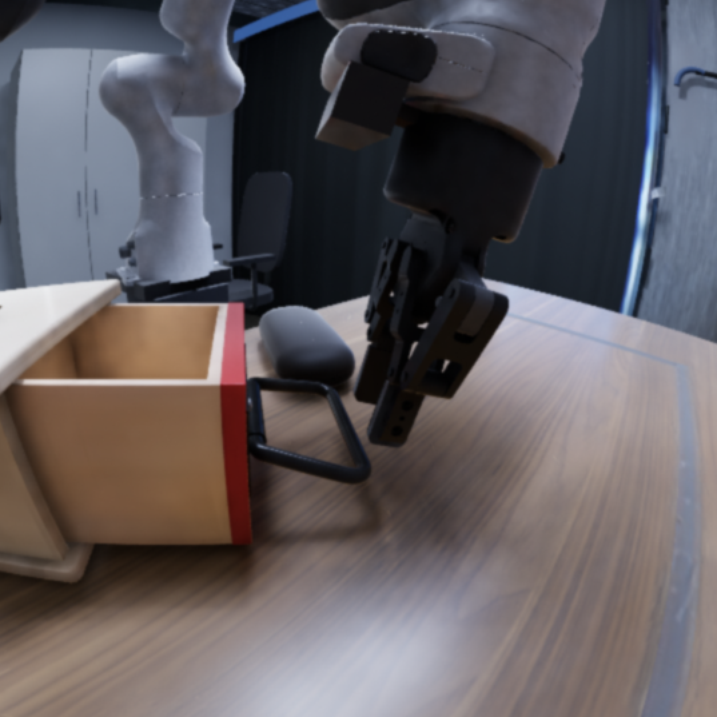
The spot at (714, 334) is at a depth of 133.6 cm.
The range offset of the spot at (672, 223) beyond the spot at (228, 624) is 120.3 cm.
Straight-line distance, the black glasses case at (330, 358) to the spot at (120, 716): 28.1 cm.
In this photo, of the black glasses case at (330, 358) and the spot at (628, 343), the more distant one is the spot at (628, 343).
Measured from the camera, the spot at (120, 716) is 10.1 cm away.
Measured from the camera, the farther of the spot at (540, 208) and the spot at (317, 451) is the spot at (540, 208).
